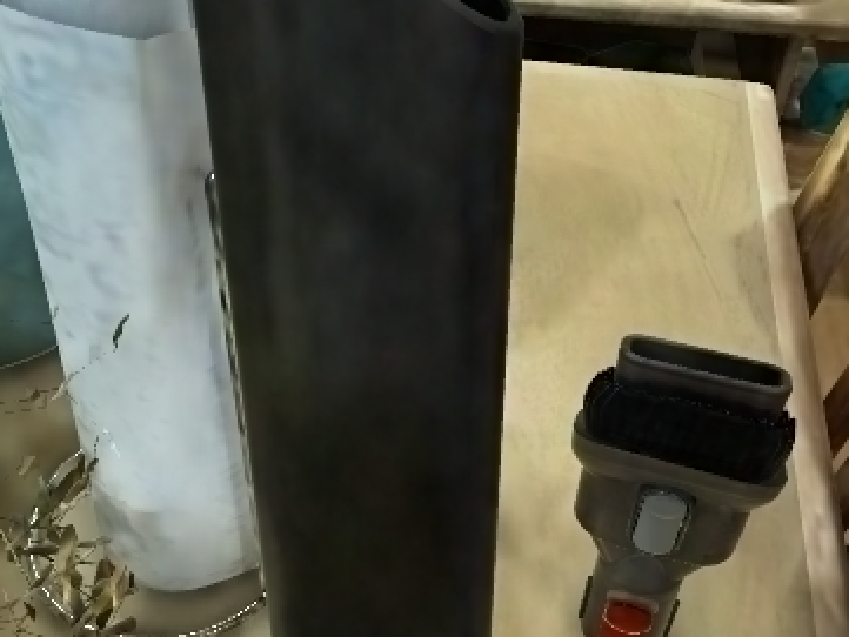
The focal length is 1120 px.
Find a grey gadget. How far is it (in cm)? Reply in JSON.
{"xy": [713, 443], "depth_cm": 36.4}
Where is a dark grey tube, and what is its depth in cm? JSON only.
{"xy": [382, 294], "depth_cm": 12.3}
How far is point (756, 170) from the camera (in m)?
0.711
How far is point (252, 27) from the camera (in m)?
0.109
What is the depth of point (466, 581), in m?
0.149
